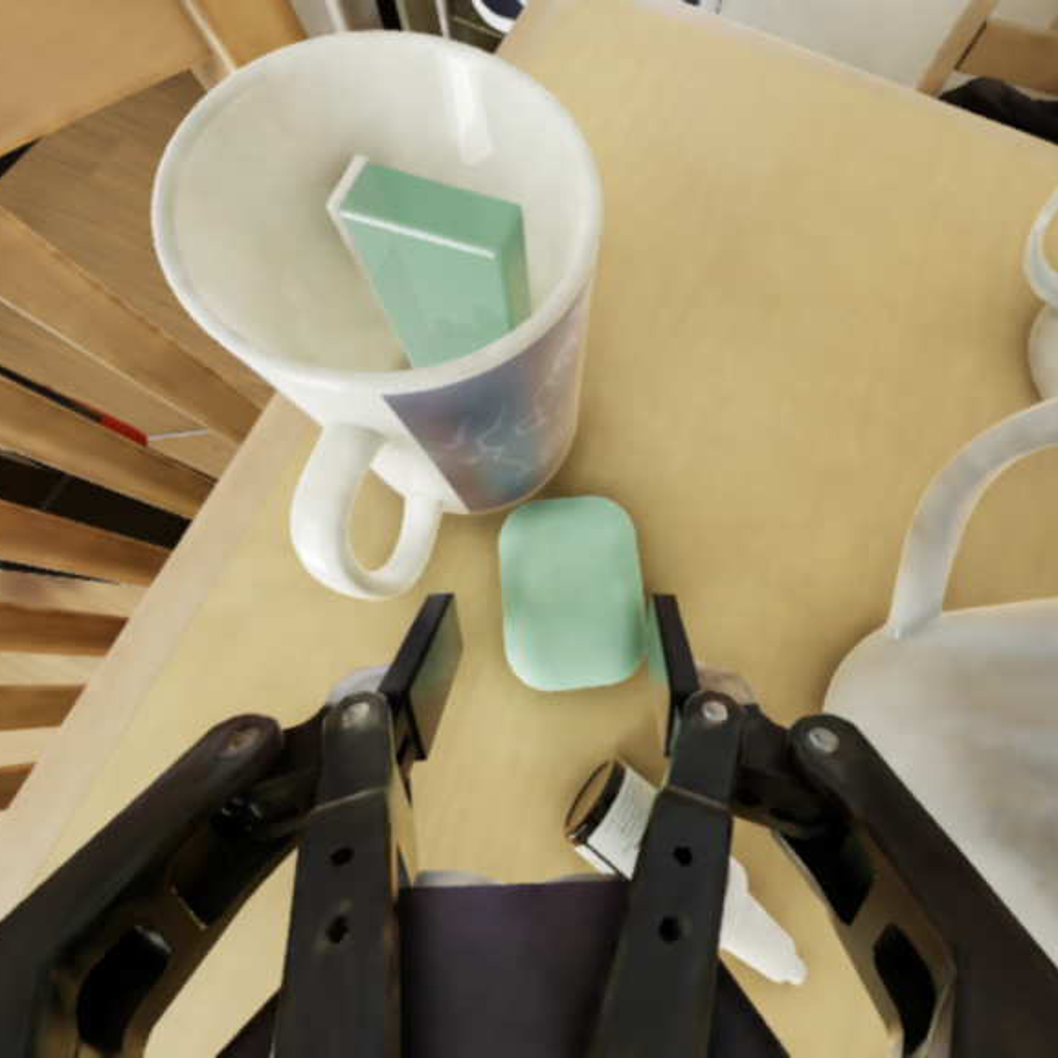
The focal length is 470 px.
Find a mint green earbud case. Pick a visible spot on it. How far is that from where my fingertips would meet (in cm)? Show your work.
Where the fingertips would meet: pixel (554, 612), depth ≈ 13.8 cm
Mint green earbud case: pixel (577, 574), depth ≈ 14.1 cm
Ahead = object depth - fingertip depth = 14.1 - 13.8 = 0.3 cm
Right of the fingertips ≈ 0.7 cm
Down from the fingertips ≈ -1.1 cm
Total distance = √(ahead² + right² + down²) = √(0.3² + 0.7² + (-1.1)²) = 1.3 cm
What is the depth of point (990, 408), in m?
0.19
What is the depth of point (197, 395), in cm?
21.5
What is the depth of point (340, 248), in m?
0.12
